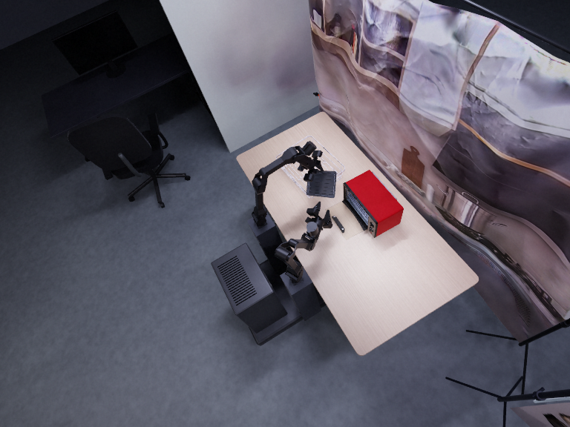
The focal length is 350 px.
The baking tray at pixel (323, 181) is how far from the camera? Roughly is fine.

Approx. 202 cm.

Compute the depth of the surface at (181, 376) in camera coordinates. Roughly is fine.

Approx. 255 cm.

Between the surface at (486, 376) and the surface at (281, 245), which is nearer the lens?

The surface at (281, 245).

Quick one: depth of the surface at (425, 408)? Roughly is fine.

Approx. 219 cm.

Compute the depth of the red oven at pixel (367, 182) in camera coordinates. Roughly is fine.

Approx. 201 cm.

